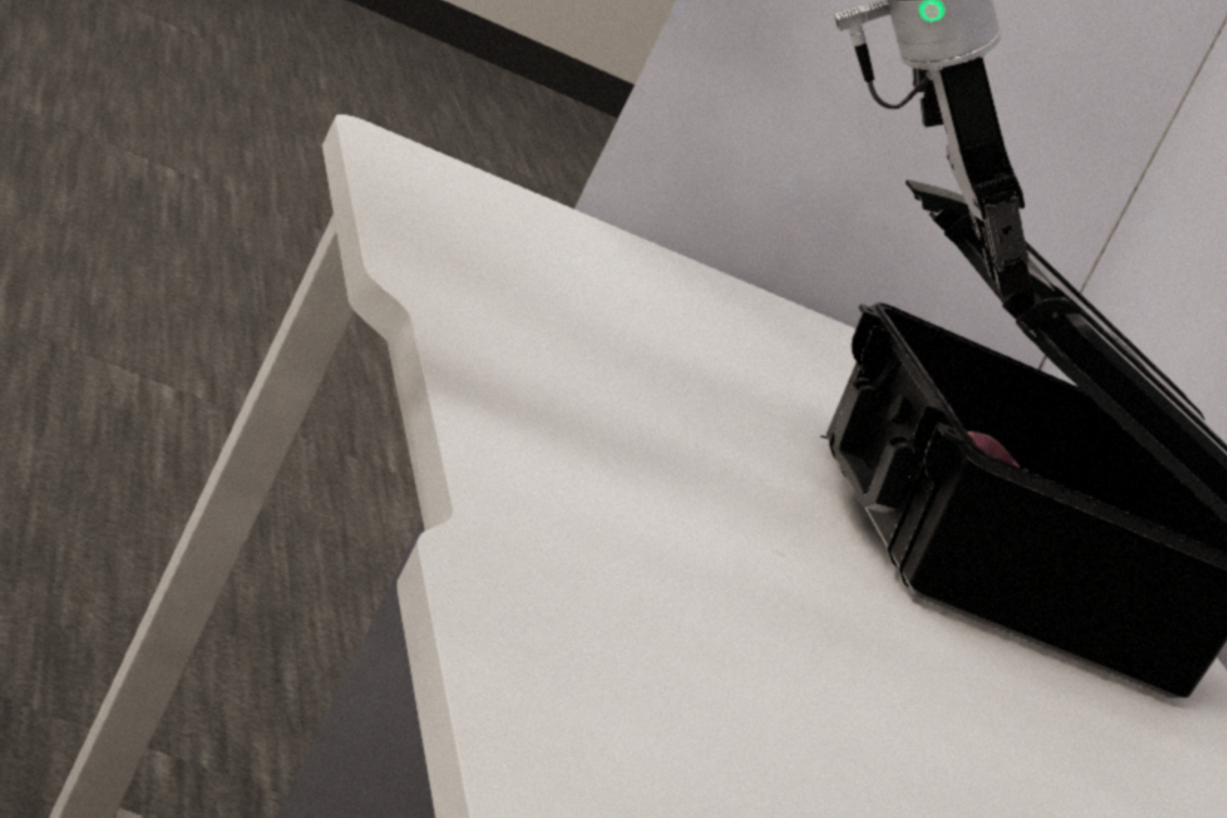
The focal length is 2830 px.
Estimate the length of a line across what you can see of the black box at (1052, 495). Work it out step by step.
Real size ≈ 32.3 cm
Opposite edges: (861, 312), (1218, 654)
Size in the image = √((1218 - 861)² + (654 - 312)²) = 494 px
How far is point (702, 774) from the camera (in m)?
1.261
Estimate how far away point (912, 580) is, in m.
1.646
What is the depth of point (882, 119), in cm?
222.0
